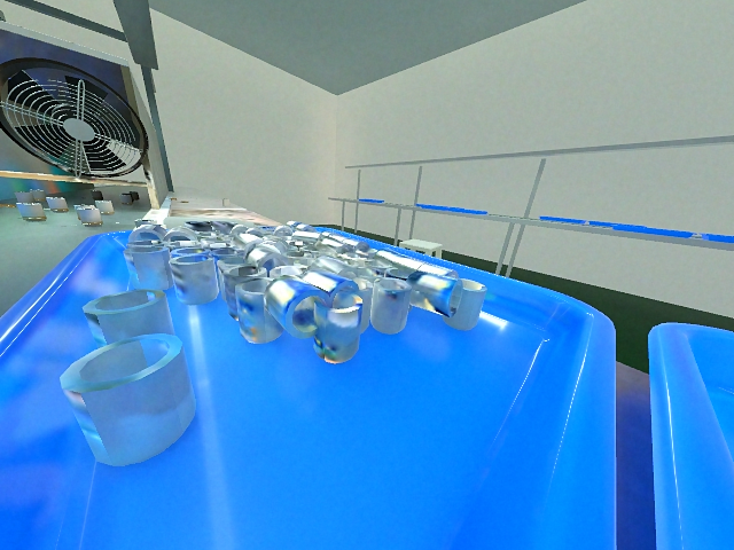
[INFO] farthest of the surface at (340,237) and the fan at (59,115): fan at (59,115)
[INFO] more remote of the surface at (219,374) and the surface at (139,350): surface at (219,374)
[INFO] the surface at (246,384) depth (cm): 9.8
[INFO] measured distance the surface at (246,384) to the surface at (692,463) (cm): 14.0
[INFO] Euclidean the surface at (340,237)–the fan at (59,115) (cm): 80.4
